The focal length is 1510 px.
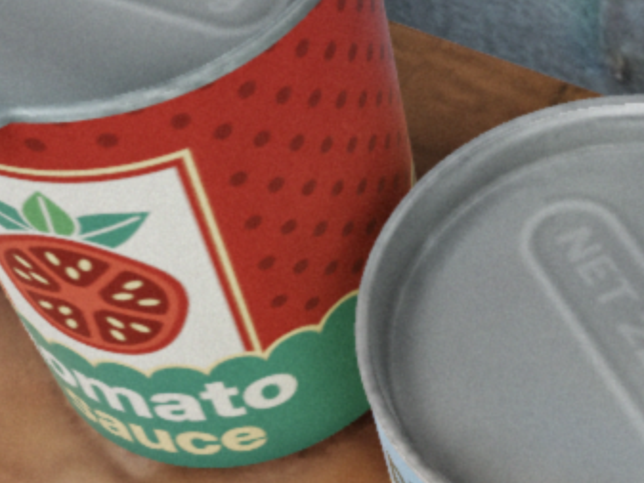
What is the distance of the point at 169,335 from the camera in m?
0.205

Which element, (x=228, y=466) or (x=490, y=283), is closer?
(x=490, y=283)

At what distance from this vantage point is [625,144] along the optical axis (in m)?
0.198

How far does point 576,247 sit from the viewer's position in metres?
0.189

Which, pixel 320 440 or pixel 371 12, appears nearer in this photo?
pixel 371 12

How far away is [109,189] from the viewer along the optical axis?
181 mm

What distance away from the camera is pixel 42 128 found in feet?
0.568

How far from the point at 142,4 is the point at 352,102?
0.029 metres

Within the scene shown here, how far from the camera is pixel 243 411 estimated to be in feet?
0.727

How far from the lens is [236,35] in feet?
0.604

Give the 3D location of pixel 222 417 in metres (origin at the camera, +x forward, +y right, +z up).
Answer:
(0.222, -0.015, -0.026)

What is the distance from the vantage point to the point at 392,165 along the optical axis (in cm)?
21.2

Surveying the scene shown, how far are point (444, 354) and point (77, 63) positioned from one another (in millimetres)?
57

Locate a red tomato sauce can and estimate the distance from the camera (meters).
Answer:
(136, 241), 0.189 meters

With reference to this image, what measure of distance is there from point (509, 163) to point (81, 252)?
0.056 metres

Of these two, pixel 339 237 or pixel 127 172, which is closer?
pixel 127 172

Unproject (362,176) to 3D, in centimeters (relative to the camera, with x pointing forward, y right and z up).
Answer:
(20.2, 0.5, 0.9)
